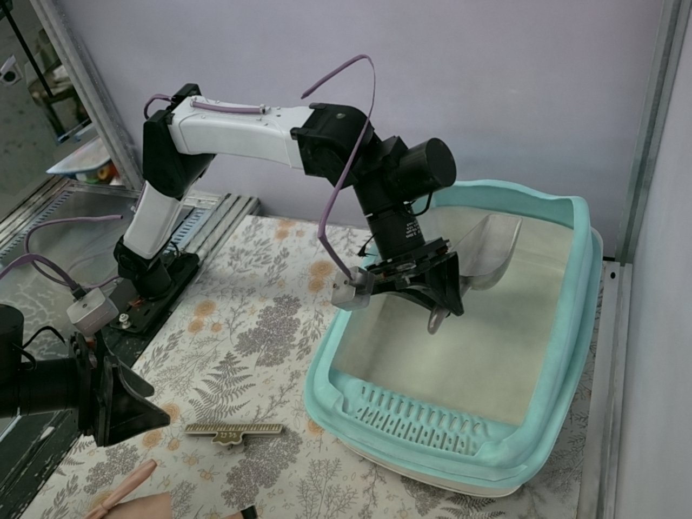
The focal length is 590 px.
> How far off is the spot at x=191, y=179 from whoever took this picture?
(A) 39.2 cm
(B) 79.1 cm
(B) 79.1 cm
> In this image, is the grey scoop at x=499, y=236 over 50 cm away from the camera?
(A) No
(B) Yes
(B) Yes
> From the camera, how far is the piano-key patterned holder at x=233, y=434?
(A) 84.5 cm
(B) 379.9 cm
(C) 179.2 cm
(A) 84.5 cm
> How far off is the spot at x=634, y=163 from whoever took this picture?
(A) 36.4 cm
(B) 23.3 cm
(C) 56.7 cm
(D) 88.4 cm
(D) 88.4 cm
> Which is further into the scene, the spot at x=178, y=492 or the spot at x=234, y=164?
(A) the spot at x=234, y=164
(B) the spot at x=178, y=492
(A) the spot at x=234, y=164
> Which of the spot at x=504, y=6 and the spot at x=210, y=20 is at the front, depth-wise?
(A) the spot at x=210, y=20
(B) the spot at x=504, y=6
(B) the spot at x=504, y=6
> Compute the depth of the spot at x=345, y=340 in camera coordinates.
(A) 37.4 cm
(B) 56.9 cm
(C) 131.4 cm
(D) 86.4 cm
(D) 86.4 cm
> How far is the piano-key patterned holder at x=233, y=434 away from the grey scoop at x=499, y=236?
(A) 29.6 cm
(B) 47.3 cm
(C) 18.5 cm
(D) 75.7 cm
(B) 47.3 cm
